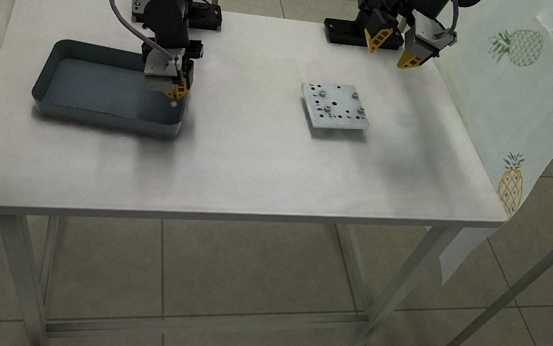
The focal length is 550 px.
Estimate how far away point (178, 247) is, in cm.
173.5
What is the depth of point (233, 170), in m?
1.002
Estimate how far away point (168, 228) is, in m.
1.772
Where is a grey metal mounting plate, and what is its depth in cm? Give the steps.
Position in the image: (334, 104)
Edges: (306, 104), (362, 106)
Span in the image = √((362 - 306)² + (106 - 104)²) = 56 px
Actual span ≈ 11.5 cm
Depth = focal length · actual span / span in the image = 550 · 11.5 / 56 = 112.9 cm
